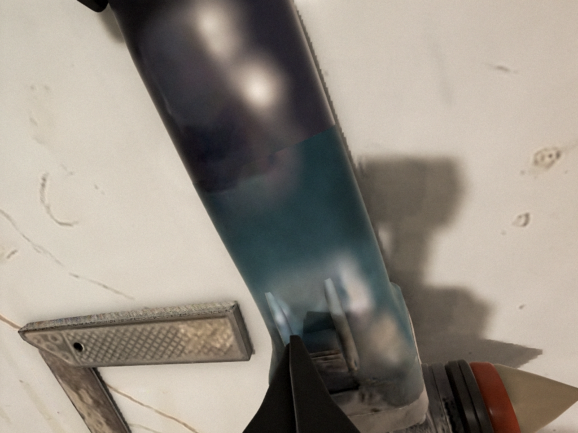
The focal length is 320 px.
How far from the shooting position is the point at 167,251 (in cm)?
20.0

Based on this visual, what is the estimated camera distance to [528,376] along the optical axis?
14.7 cm

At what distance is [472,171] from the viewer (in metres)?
0.154

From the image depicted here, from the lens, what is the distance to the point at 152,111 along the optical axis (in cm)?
16.8

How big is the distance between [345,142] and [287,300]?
0.083 metres

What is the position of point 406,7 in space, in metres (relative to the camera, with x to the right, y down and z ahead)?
(0.049, -0.088, 0.134)

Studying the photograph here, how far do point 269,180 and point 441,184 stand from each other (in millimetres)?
98

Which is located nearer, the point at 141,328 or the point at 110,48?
the point at 110,48

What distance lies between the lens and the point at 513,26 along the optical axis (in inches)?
5.15

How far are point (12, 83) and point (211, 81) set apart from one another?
0.495 feet

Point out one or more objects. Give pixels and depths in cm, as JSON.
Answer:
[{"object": "metal try square", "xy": [114, 347], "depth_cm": 22.5}]

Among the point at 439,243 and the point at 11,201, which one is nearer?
the point at 439,243

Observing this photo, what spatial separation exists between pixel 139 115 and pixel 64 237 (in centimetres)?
10.2

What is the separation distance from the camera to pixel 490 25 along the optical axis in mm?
132

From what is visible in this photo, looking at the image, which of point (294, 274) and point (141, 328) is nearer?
point (294, 274)

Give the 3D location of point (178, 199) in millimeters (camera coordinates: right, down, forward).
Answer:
(-64, -10, 185)

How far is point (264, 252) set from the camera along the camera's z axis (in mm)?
116

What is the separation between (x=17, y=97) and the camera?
177 mm
